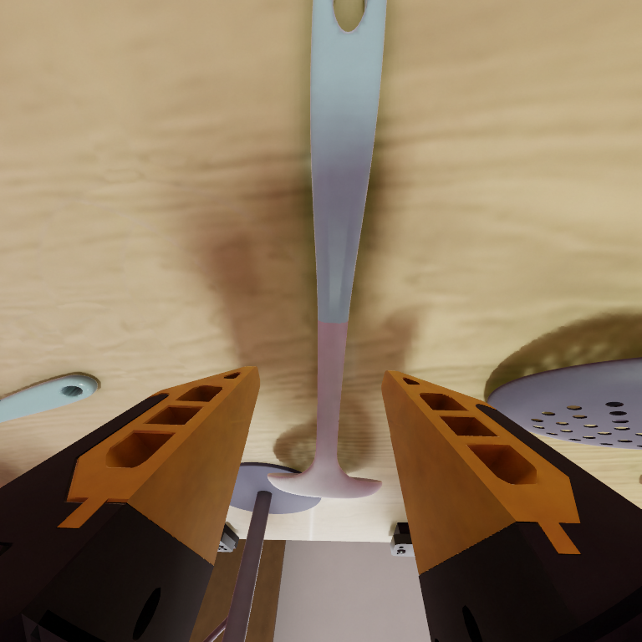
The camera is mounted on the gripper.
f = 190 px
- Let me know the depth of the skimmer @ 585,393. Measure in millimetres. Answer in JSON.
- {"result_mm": 101}
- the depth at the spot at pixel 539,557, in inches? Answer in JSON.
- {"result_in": 1.2}
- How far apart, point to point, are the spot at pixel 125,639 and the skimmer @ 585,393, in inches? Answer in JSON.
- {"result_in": 7.3}
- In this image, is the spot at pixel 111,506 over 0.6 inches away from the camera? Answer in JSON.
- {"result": true}
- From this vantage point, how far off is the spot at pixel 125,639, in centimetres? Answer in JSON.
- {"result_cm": 3.5}
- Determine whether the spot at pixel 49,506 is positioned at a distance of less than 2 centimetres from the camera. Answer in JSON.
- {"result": false}
